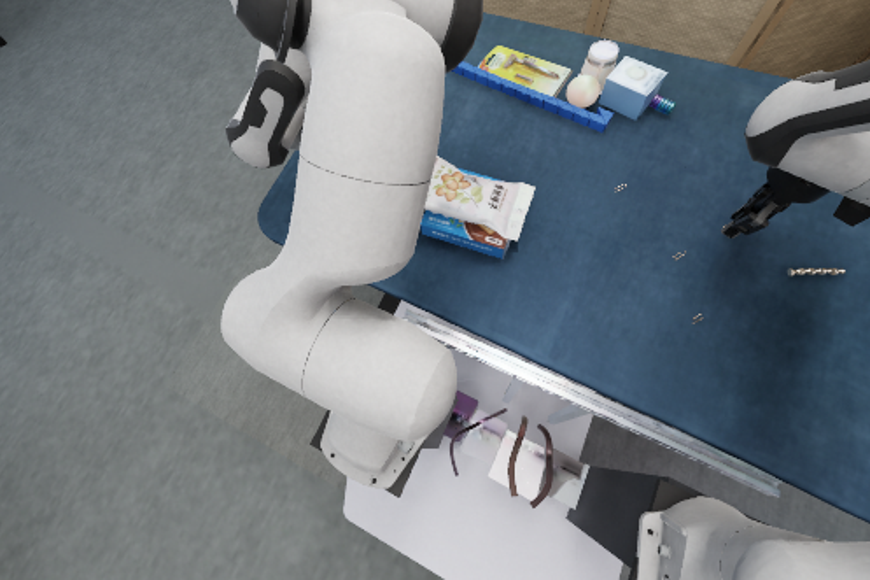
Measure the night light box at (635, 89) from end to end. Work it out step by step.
Actual span ≈ 9.5 cm
Endpoints: (609, 76), (652, 98)
Apparent span = √((652 − 609)² + (98 − 76)²) = 48 px
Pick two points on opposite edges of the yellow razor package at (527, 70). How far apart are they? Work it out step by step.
Actual span ≈ 19.5 cm
Endpoints: (484, 56), (565, 83)
Apparent span = √((565 − 484)² + (83 − 56)²) = 85 px
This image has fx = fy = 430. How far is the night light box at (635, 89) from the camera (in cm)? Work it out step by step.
Distance from the camera = focal length × actual span ÷ apparent span = 430 × 9.5 ÷ 48 = 85.1 cm
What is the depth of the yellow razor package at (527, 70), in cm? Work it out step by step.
Distance from the camera = focal length × actual span ÷ apparent span = 430 × 19.5 ÷ 85 = 98.6 cm
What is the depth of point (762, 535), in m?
0.453
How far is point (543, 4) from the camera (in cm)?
149.1
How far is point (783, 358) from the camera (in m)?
0.676
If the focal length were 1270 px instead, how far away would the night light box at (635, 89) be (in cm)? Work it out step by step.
Distance from the camera = focal length × actual span ÷ apparent span = 1270 × 9.5 ÷ 48 = 251.4 cm
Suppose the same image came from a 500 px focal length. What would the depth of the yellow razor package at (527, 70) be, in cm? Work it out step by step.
Distance from the camera = focal length × actual span ÷ apparent span = 500 × 19.5 ÷ 85 = 114.7 cm
